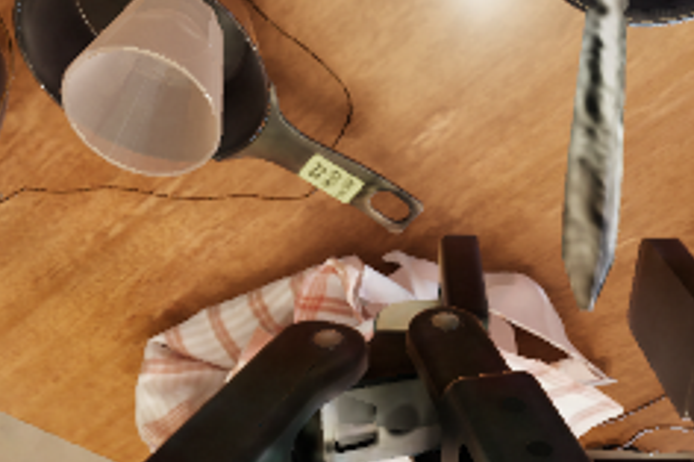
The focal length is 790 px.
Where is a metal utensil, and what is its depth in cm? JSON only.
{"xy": [607, 92], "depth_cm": 21.4}
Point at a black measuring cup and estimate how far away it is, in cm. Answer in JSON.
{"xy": [74, 16], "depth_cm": 30.8}
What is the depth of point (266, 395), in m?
0.105
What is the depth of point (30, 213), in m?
0.390
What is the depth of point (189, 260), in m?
0.415
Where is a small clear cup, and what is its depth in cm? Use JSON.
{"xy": [145, 77], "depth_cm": 31.2}
